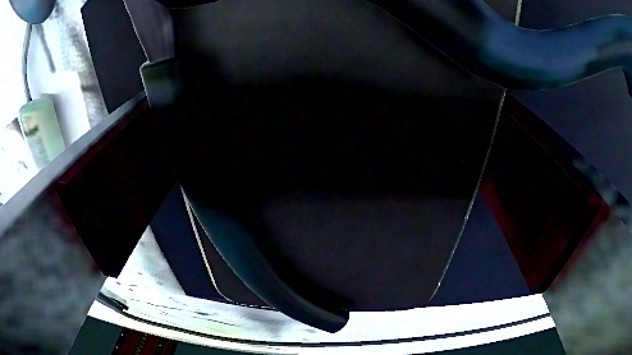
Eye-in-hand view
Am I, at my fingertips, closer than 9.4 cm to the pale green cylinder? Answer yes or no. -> No.
